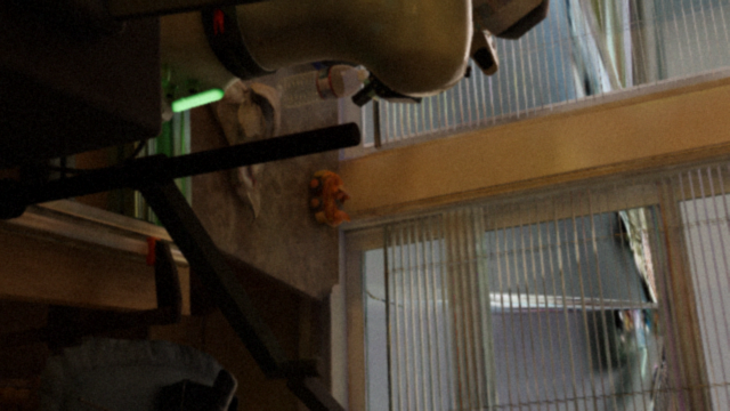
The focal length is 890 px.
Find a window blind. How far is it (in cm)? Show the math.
Position in the image: (477, 346)
Opposite edges: (442, 314), (490, 308)
Size in the image = sqrt((490 - 442)**2 + (314 - 308)**2) = 48 px
Actual size ~ 10.7 cm
Distance from the camera = focal length * actual size / size in the image = 890 * 10.7 / 48 = 198.4 cm
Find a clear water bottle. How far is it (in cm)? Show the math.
Position in the image: (316, 91)
Opposite edges: (315, 70), (322, 101)
Size in the image = sqrt((322 - 315)**2 + (101 - 70)**2) = 32 px
Actual size ~ 6.2 cm
Distance from the camera = focal length * actual size / size in the image = 890 * 6.2 / 32 = 172.4 cm
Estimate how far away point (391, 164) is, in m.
2.100
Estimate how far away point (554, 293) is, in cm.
185.9
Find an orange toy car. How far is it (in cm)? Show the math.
Position in the image: (330, 206)
Opposite edges: (329, 170), (329, 228)
Size in the image = 228 - 170 = 58 px
Actual size ~ 12.3 cm
Distance from the camera = focal length * actual size / size in the image = 890 * 12.3 / 58 = 188.7 cm
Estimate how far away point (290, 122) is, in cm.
186.2
